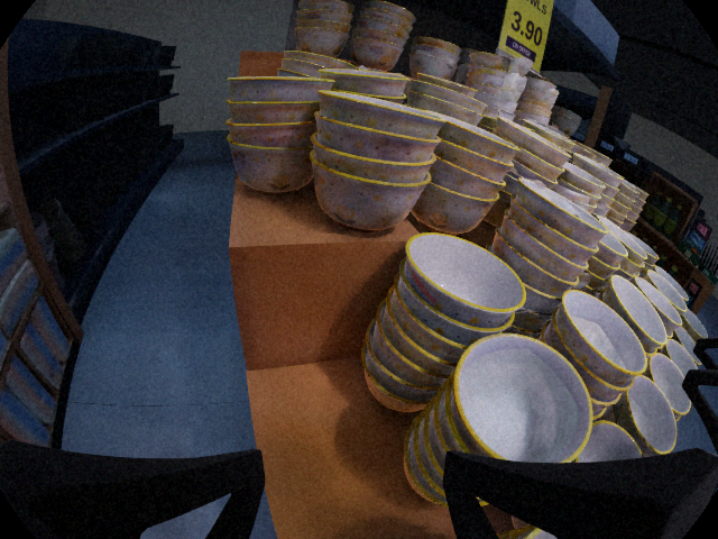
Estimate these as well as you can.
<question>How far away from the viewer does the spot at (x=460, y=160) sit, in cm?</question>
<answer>Its depth is about 26.2 cm.</answer>
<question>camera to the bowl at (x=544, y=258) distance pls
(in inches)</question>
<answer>It's 9.6 in away.</answer>
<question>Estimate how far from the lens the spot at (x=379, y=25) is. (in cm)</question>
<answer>It's 43.0 cm away.</answer>
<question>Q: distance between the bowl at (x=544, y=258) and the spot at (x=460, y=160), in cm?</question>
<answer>About 12.8 cm.</answer>
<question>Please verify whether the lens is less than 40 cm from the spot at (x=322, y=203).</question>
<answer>Yes</answer>
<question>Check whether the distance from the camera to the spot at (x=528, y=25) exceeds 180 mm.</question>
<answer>Yes</answer>
